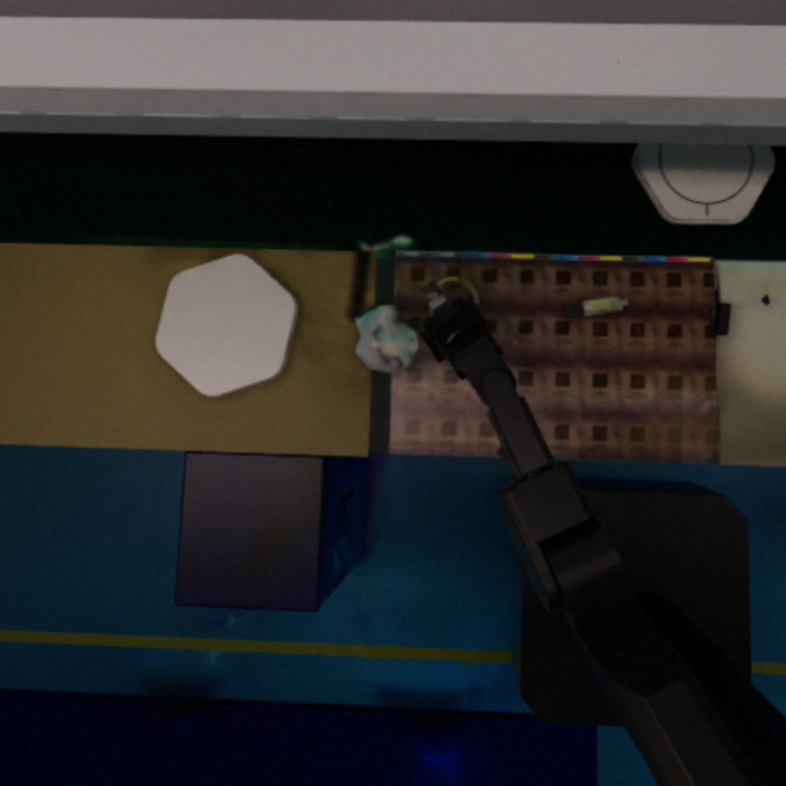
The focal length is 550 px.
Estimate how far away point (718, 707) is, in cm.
95.1
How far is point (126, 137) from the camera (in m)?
1.065
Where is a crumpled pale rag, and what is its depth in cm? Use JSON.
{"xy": [380, 326], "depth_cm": 95.0}
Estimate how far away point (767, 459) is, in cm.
96.1
